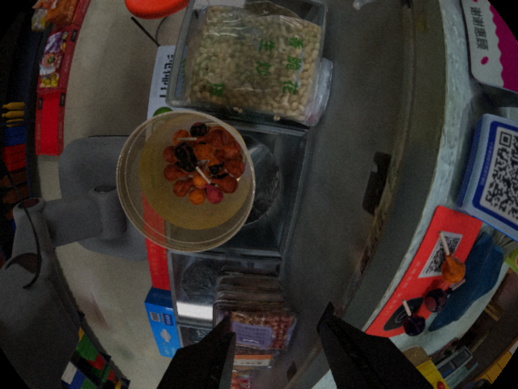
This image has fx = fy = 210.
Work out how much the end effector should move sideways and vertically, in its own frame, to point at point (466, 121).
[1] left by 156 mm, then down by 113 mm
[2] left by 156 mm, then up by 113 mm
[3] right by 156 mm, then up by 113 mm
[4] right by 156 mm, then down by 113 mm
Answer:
[3] right by 156 mm, then up by 113 mm
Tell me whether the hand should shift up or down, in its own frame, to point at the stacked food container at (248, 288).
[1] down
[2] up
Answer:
[1] down
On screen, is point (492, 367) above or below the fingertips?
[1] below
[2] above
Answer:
[1] below
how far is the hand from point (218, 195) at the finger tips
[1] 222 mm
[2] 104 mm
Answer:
[1] 222 mm
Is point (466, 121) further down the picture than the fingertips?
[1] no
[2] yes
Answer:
[1] no
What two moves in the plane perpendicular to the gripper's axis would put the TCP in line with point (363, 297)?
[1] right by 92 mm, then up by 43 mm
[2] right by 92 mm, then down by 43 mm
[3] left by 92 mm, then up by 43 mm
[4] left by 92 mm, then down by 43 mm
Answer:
[2] right by 92 mm, then down by 43 mm
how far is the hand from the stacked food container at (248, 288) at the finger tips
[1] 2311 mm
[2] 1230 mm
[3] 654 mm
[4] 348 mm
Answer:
[4] 348 mm
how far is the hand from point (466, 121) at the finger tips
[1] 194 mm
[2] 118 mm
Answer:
[1] 194 mm
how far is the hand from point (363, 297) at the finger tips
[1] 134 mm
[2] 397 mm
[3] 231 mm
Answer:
[1] 134 mm
